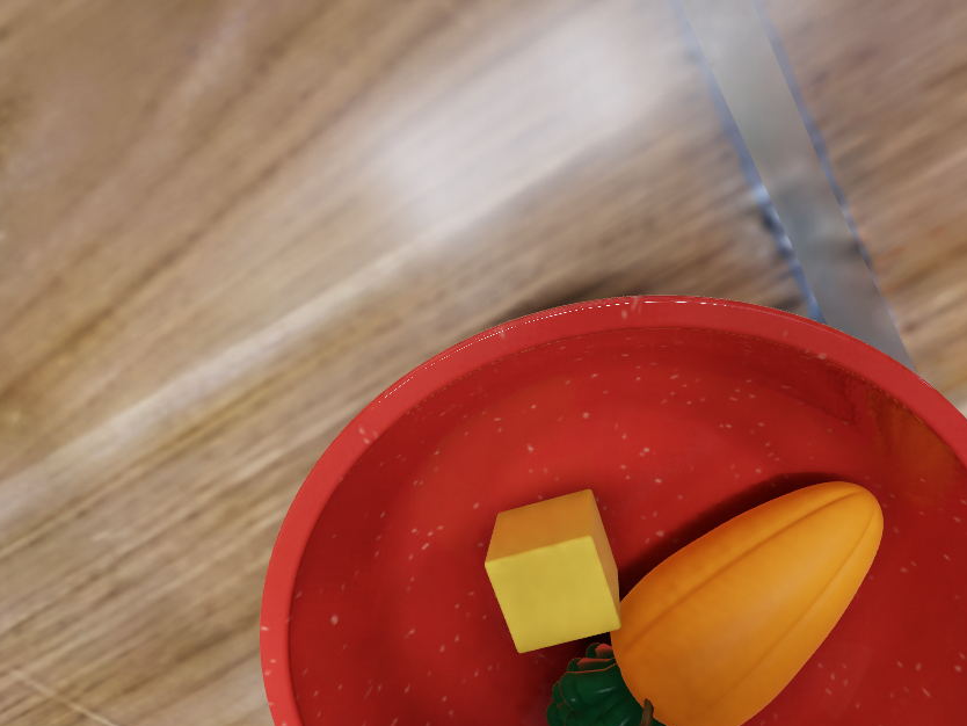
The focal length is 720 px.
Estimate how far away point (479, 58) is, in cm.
16.4
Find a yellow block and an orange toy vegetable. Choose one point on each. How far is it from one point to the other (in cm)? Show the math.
Yellow block: at (539, 580), depth ≈ 17.0 cm
Orange toy vegetable: at (721, 665), depth ≈ 16.0 cm
Offset in the image plane ≈ 4.4 cm
Depth offset = 17.0 - 16.0 = 1.0 cm
Straight-line distance = √(offset in the image plane² + depth offset²) = √(4.4² + 1.0²) = 4.5 cm
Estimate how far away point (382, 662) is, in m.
0.181
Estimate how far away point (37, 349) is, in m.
0.186
